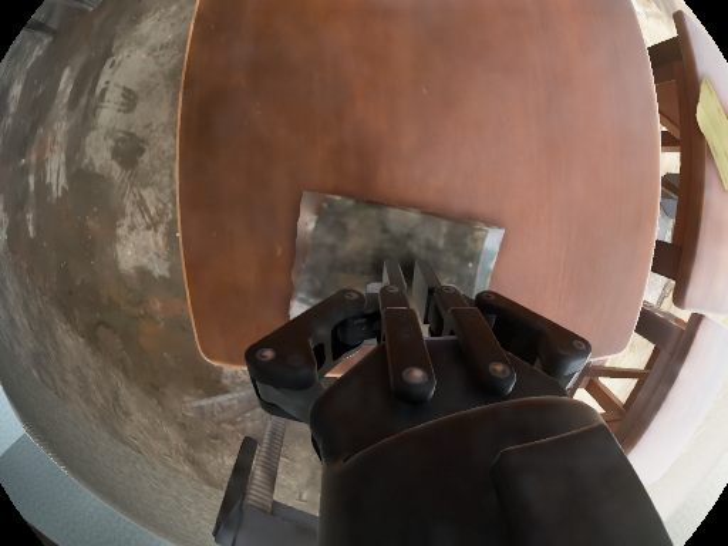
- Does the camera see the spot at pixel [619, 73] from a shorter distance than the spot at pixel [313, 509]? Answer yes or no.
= yes
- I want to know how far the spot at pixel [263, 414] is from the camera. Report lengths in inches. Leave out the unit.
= 31.9
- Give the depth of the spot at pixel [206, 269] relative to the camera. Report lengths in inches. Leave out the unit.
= 7.1
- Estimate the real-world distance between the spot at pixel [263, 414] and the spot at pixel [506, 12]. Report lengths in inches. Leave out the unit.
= 40.4
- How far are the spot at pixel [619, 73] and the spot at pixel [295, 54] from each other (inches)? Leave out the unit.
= 10.2
